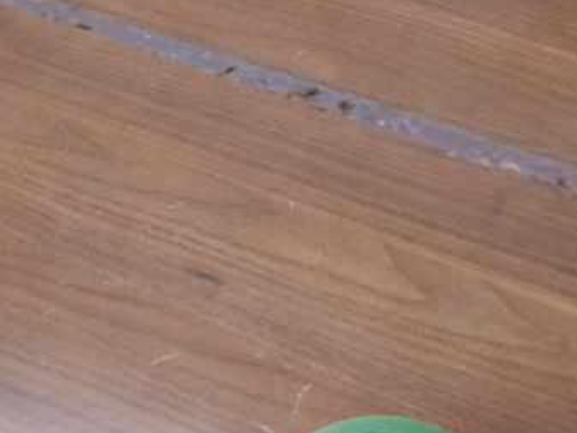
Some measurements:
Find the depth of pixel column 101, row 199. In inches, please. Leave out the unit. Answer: 15.1
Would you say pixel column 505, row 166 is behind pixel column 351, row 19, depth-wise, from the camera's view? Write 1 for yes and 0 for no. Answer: 0
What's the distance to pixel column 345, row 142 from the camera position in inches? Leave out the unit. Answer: 14.9
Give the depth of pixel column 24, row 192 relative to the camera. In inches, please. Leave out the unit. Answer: 15.4
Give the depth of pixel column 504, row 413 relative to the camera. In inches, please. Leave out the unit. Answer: 11.5
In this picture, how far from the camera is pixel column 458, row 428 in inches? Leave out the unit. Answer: 11.5
